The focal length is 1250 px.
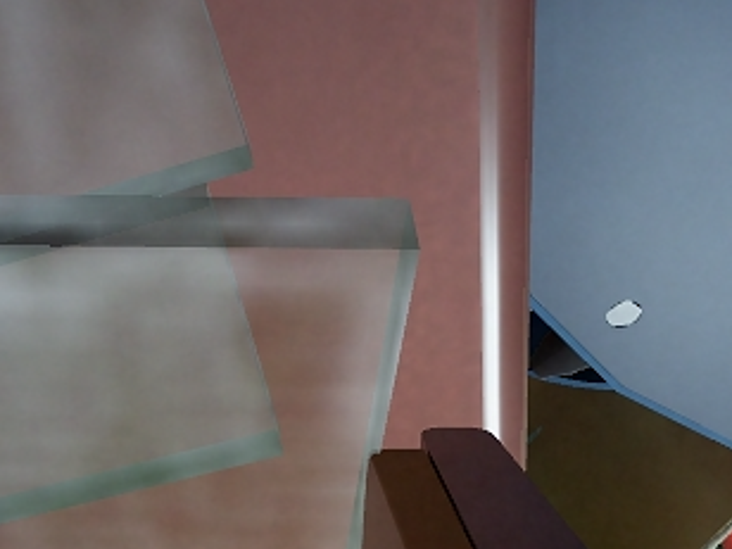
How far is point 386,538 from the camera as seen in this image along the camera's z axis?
6.3cm

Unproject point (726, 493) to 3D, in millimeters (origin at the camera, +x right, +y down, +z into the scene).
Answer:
(168, 105, 622)

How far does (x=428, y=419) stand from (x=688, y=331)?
1.253ft

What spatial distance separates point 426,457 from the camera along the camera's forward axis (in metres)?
0.07

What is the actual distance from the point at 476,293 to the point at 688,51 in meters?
0.32

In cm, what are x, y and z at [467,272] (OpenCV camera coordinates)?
(0.9, 0.0, 11.8)

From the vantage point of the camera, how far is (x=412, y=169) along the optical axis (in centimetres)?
11.0

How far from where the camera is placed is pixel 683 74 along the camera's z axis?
424 millimetres

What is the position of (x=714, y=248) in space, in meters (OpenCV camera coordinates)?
(0.120, -0.008, 0.470)

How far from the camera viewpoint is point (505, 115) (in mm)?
108

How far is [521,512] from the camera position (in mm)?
61

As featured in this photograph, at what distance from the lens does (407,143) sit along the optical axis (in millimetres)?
108

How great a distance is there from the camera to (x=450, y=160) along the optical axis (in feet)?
0.36

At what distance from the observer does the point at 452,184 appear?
11.1cm
